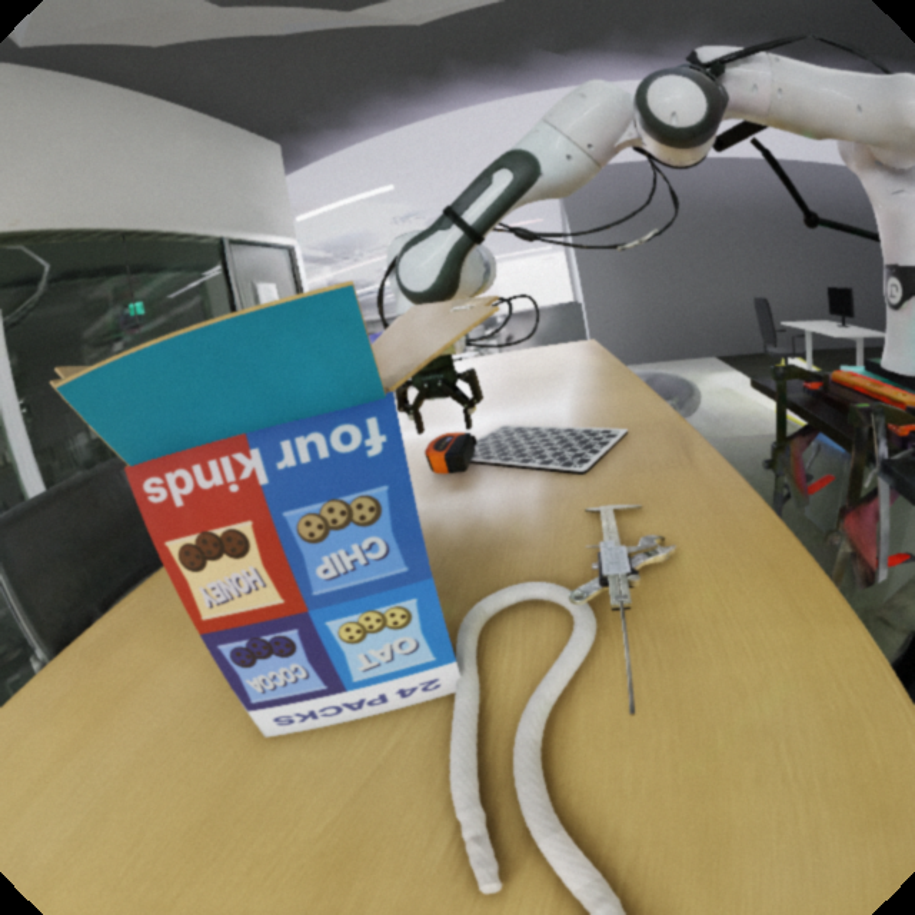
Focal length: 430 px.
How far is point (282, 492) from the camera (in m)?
0.22
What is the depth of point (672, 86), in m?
0.29
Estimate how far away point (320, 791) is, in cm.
21.5
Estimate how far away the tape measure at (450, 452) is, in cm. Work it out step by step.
True size ≈ 9.0 cm
Opposite edges: (424, 452), (474, 452)
Size in pixels = 474 - 424 = 50 px
Depth = focal length · true size / size in pixels = 430 · 9.0 / 50 = 77.4 cm
